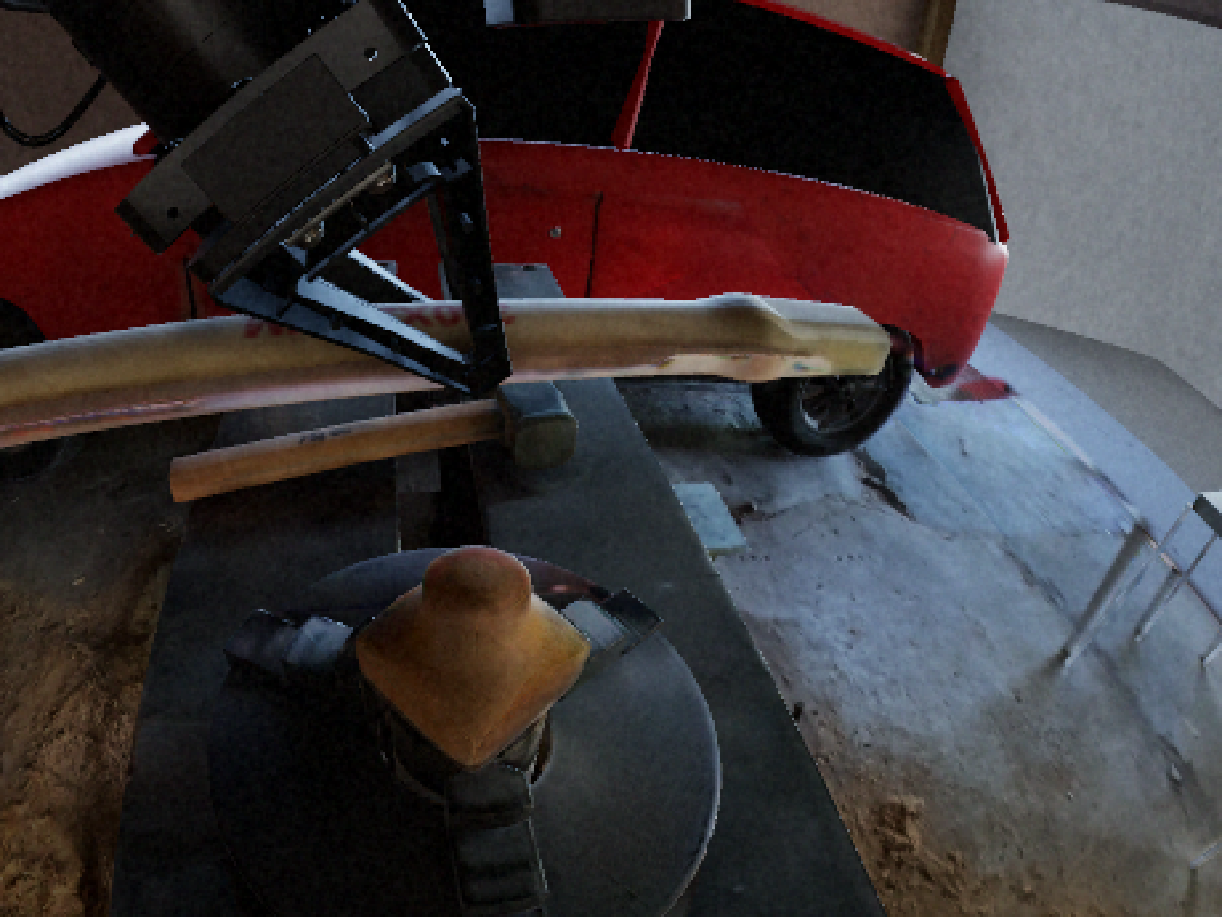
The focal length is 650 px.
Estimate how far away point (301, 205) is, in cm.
11.2
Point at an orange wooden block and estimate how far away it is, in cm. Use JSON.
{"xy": [484, 695], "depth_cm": 16.2}
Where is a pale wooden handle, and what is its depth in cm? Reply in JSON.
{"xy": [176, 386], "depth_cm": 14.6}
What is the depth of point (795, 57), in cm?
133.4
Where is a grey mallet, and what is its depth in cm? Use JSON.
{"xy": [529, 421], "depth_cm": 43.2}
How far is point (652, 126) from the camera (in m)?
1.344
